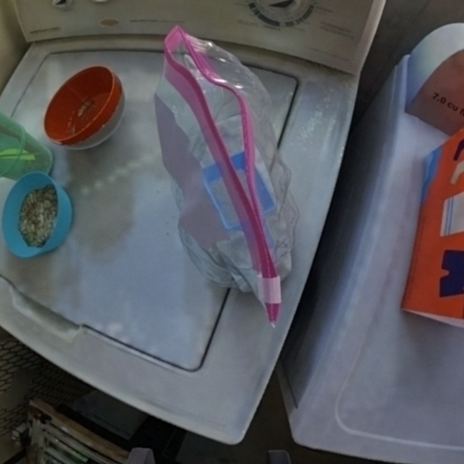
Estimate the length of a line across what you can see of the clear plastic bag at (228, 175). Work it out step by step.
Physical size ≈ 9.2 cm
Opposite edges: (171, 189), (284, 163)
Apparent size = √((284 - 171)² + (189 - 163)²) = 116 px
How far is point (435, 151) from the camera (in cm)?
30.1
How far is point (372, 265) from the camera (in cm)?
33.1
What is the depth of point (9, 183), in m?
0.386
